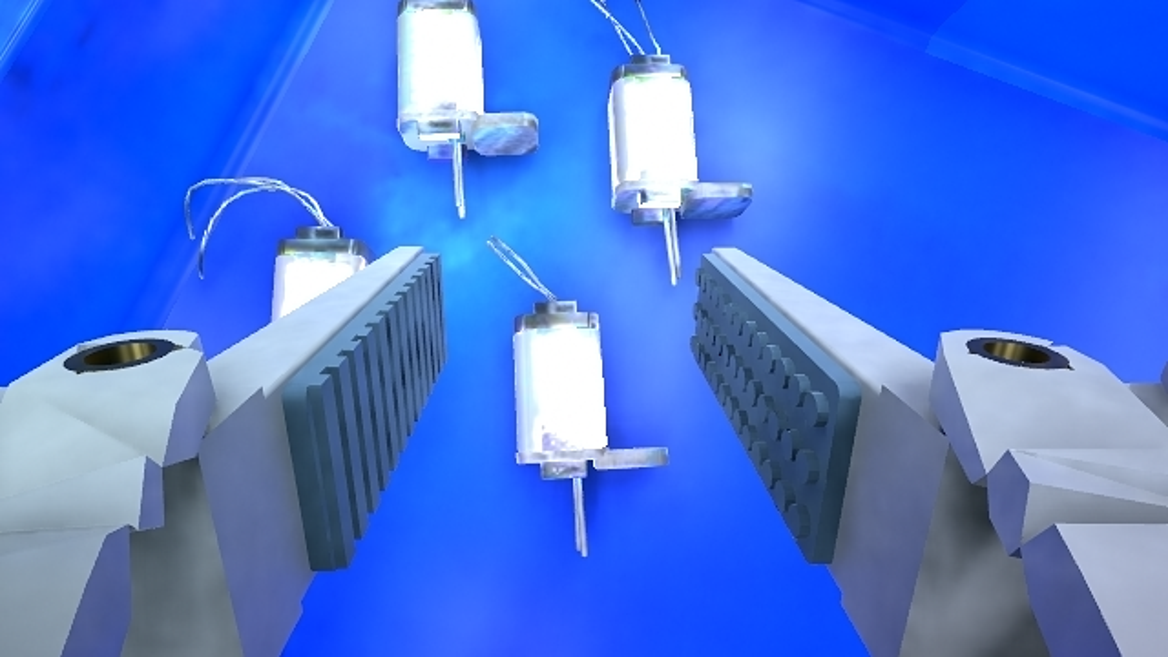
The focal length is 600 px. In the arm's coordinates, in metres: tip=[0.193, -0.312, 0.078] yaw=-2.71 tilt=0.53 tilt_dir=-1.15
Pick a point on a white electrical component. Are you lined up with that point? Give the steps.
White electrical component: at (449, 104)
Spot straight below the gripper: (564, 357)
Error right in the image ≈ -0.034 m
Error up in the image ≈ 0.075 m
Image right, in the arm's axes = (cos(yaw), sin(yaw)) = (cos(-2.71), sin(-2.71)) = (-0.908, -0.418)
Image up, in the arm's axes = (-sin(yaw), cos(yaw)) = (0.418, -0.908)
Move = error right · image right + error up · image up = -0.034 · (-0.908, -0.418) + 0.075 · (0.418, -0.908) = (0.062, -0.054) m
New position = tip + move = (0.193, -0.312) + (0.062, -0.054) = (0.255, -0.366) m
Distance to move = √(0.062² + (-0.054)²) = 0.082 m
Lined up (within 0.02 m)? 0.082 ≥ 0.02, so no
